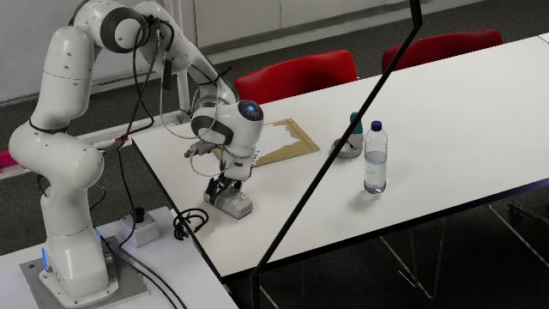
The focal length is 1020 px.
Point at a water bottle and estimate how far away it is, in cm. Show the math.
Location: (379, 155)
Edges: (364, 161), (386, 161)
Size in the image = 386 − 364 = 22 px
Real size ≈ 6.0 cm
Depth = focal length × real size ÷ size in the image = 1020 × 6.0 ÷ 22 = 278.2 cm
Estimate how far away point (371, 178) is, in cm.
279.2
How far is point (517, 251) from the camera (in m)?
3.760
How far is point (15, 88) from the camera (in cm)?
303.0
